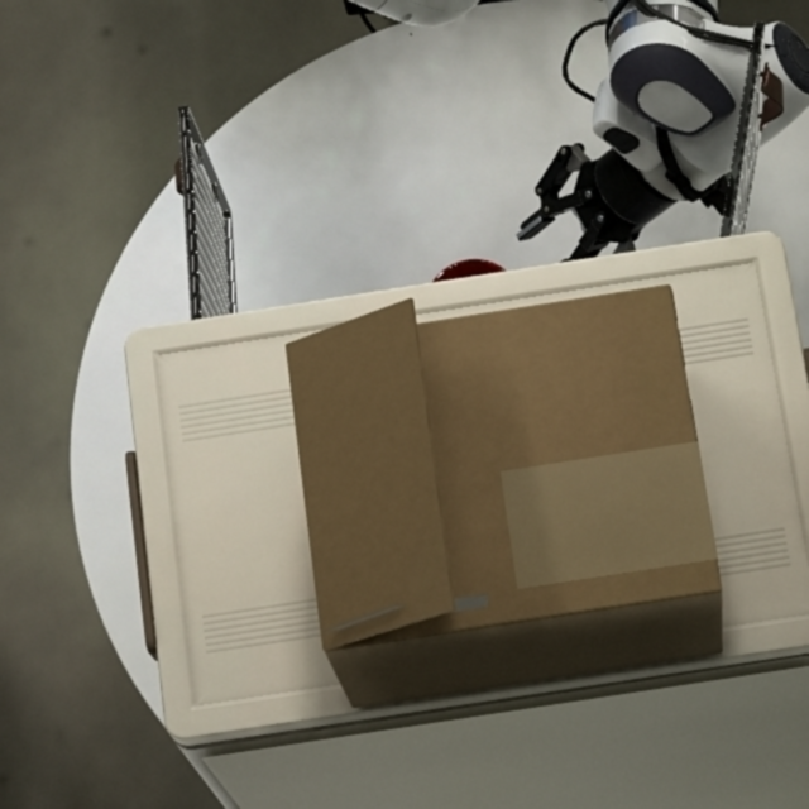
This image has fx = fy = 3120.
> The brown cardboard box near (422, 477) — how wide is it in reality?
(A) 0.13m
(B) 0.25m
(C) 0.06m
B
